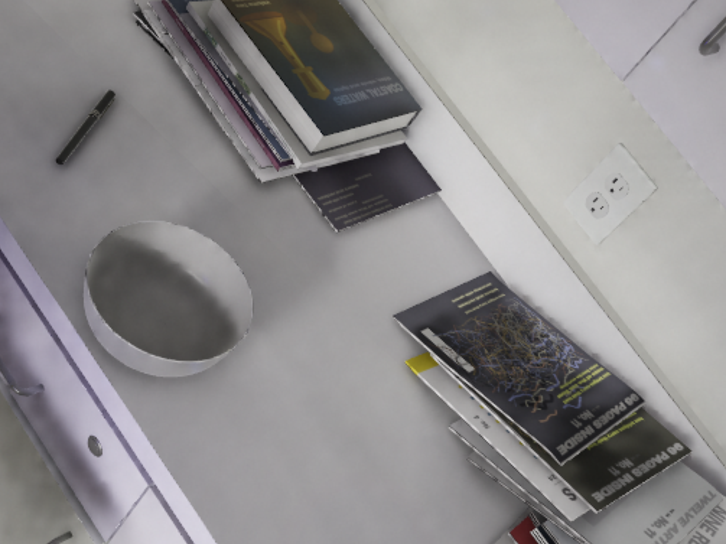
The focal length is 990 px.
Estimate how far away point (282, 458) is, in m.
1.031
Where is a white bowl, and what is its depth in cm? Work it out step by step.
Location: (139, 290)
Edge pixels: (84, 298), (252, 298)
Span in pixels = 252 - 84 = 168 px
True span ≈ 17.4 cm
Distance from the camera = focal length * true span / span in pixels = 990 * 17.4 / 168 = 102.5 cm
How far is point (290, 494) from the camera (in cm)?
101.4
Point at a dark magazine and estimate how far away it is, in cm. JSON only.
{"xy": [621, 452], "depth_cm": 117.0}
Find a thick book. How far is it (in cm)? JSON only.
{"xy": [318, 95], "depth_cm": 123.3}
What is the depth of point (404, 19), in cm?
134.6
